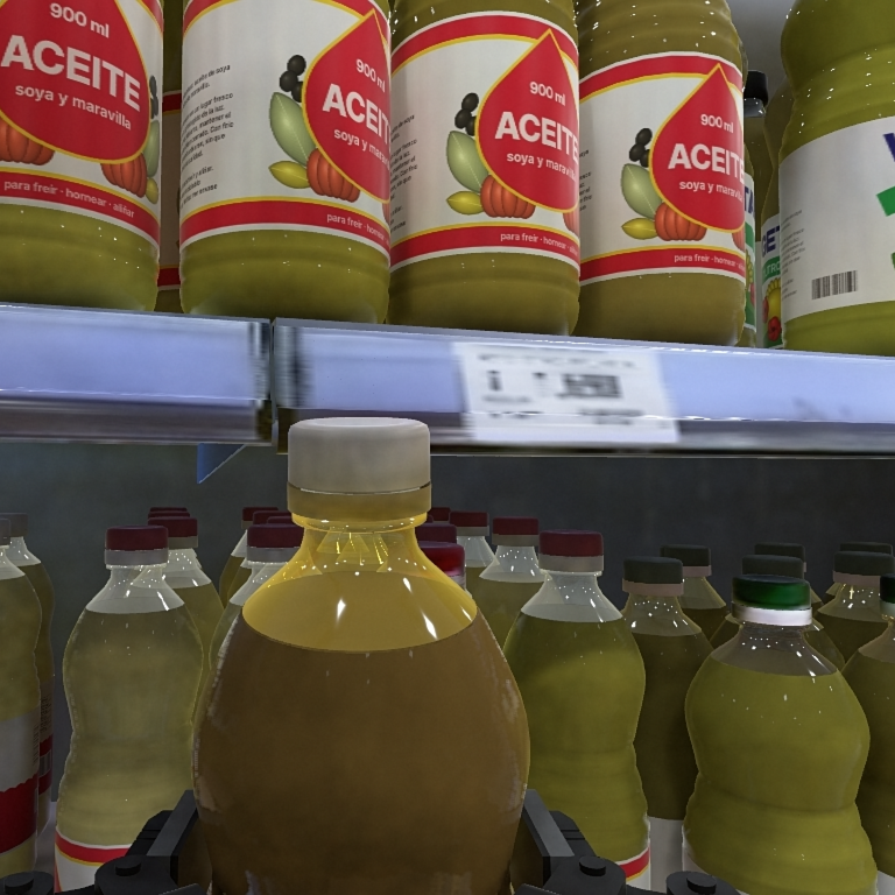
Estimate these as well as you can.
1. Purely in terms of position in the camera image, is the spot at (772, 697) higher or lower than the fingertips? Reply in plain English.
The spot at (772, 697) is higher in the camera image.
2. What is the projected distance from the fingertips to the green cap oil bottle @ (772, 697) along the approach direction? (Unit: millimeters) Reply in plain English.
Counting only the direction the gripper points, the green cap oil bottle @ (772, 697) is ahead of the jaw tips by 145 millimetres.
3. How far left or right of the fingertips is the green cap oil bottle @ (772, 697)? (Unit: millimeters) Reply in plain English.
Laterally, the green cap oil bottle @ (772, 697) lies away from the gripper tips by 188 millimetres right.
